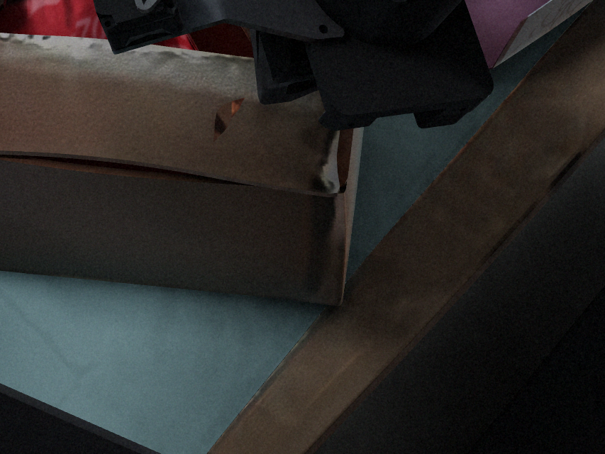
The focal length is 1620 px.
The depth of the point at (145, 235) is 73.0 centimeters.
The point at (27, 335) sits 78.6 centimeters from the camera.
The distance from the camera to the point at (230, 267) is 76.1 centimeters.
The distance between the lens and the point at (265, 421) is 77.1 centimeters.
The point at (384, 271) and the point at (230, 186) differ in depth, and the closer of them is the point at (230, 186).
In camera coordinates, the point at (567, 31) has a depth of 86.4 centimeters.
